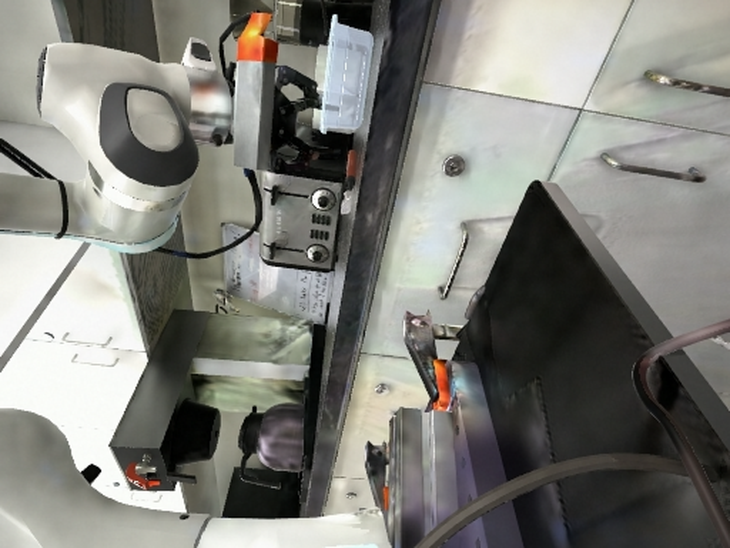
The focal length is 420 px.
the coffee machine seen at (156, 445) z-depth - 91.5 cm.
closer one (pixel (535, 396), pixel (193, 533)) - Pixel (535, 396).
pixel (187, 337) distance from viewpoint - 115.4 cm.
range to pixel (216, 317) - 122.9 cm.
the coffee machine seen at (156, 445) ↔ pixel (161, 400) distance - 11.7 cm.
